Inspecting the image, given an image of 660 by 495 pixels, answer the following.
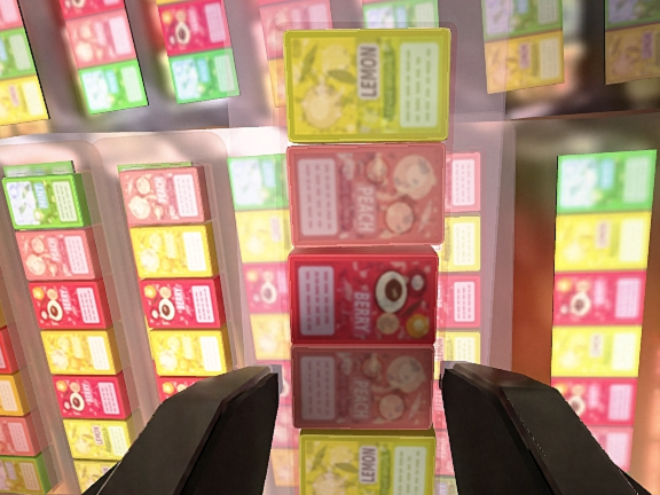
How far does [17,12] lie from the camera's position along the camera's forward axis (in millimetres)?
175

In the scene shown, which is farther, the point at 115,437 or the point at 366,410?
the point at 115,437

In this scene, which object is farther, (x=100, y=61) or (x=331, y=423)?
(x=100, y=61)

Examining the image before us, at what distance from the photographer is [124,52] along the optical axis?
0.17 metres

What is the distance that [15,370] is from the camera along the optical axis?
0.540 feet

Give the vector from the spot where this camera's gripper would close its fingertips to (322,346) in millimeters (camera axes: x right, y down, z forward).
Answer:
(-8, -7, -7)

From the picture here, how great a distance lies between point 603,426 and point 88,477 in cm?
18.0

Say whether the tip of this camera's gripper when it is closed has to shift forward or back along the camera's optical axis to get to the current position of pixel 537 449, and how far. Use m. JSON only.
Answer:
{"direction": "back", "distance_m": 0.042}

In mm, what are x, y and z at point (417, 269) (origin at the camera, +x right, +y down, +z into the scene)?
(15, 4, 71)

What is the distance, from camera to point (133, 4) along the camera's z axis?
0.545 feet

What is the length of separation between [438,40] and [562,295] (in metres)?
0.09

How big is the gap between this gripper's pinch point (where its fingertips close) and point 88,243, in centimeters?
10.6

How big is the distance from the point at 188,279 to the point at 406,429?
88 mm

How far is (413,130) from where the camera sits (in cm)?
6.7

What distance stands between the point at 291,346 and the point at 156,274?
0.266 feet

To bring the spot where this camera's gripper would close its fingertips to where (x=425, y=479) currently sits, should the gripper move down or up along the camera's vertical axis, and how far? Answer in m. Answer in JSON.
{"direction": "down", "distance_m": 0.019}

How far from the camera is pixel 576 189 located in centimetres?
11.7

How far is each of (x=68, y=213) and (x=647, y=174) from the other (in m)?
0.17

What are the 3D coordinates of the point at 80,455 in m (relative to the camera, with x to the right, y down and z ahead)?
(-0.089, 0.075, 0.167)

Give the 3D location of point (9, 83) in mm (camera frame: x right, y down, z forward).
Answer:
(-125, -65, 183)

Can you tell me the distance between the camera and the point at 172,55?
16.7 centimetres

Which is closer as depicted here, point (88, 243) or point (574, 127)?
point (574, 127)

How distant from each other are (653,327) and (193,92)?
0.17m

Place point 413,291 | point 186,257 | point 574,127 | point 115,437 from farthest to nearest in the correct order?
1. point 115,437
2. point 186,257
3. point 574,127
4. point 413,291

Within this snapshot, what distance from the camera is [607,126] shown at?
11.2 centimetres

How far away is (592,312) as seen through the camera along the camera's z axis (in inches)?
4.87

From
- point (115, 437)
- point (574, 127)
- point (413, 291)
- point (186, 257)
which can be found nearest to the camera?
point (413, 291)
